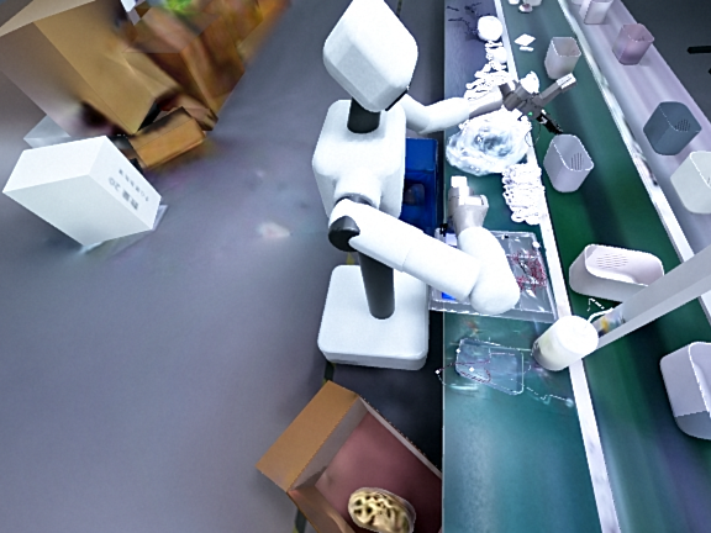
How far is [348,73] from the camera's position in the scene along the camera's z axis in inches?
21.58

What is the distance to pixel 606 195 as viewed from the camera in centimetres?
114.7

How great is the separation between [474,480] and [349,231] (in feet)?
2.219

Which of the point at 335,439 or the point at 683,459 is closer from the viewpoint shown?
the point at 683,459

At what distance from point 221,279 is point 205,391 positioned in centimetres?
68.7

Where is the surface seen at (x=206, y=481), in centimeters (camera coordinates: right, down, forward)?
(-66.9, 97.8, 147.0)

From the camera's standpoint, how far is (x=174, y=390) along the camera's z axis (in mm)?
1719

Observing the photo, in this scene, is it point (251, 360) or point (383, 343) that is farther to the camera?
point (251, 360)

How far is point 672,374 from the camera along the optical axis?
76.4 cm

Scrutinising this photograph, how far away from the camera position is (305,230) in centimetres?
220.4

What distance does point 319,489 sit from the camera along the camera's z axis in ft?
4.548

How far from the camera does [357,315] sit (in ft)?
5.000

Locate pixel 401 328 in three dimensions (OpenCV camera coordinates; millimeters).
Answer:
(221, 293, 1457)

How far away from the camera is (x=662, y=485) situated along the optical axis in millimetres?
684

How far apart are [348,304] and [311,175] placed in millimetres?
1336

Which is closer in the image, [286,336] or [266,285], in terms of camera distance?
[286,336]

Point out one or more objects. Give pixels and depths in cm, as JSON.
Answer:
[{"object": "plastic bag", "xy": [480, 154], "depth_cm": 126.2}, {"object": "clear plastic box", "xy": [505, 365], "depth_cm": 86.9}, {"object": "light grey container", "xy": [706, 396], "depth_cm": 75.8}]

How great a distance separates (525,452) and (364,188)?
75.5cm
